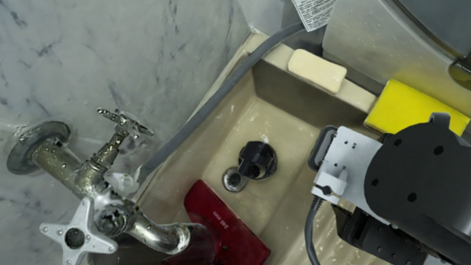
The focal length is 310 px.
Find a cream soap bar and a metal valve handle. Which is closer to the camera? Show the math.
Cream soap bar: pixel (322, 70), depth ≈ 48.1 cm
Metal valve handle: pixel (127, 121), depth ≈ 25.8 cm
Depths: 25.8 < 48.1
Closer: metal valve handle
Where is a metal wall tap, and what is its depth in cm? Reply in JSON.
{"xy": [38, 140], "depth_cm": 26.2}
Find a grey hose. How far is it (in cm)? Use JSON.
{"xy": [194, 124], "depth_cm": 44.2}
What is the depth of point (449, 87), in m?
0.41
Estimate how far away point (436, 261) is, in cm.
118.2
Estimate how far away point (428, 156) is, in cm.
15.5
